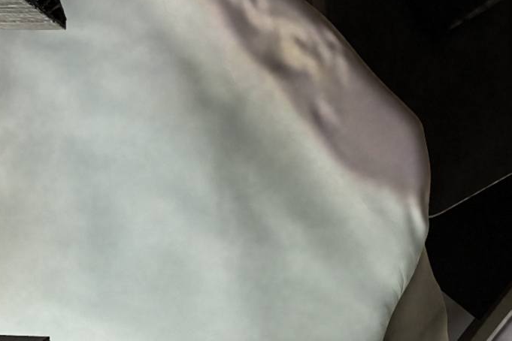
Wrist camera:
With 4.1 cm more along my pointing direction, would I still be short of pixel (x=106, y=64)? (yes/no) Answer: yes
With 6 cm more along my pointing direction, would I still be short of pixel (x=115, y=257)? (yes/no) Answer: yes
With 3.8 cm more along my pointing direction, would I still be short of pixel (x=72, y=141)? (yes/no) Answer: yes
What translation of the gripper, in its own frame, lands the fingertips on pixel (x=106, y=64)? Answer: left 1.2 cm, up 6.6 cm and forward 8.0 cm
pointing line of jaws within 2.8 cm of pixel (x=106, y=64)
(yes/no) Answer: no
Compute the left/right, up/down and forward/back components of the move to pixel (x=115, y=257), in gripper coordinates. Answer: left 0.5 cm, down 4.4 cm and forward 8.2 cm
